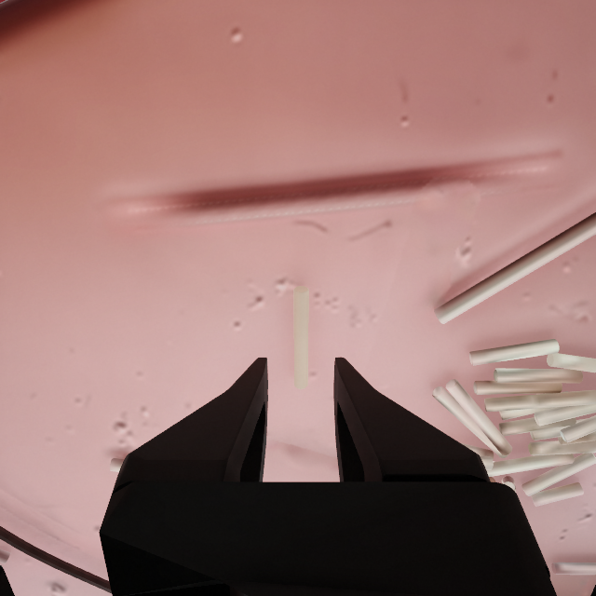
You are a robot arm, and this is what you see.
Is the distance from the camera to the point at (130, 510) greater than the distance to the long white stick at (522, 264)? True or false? false
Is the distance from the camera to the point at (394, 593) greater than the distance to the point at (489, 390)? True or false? false
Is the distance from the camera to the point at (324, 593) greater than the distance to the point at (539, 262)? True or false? false
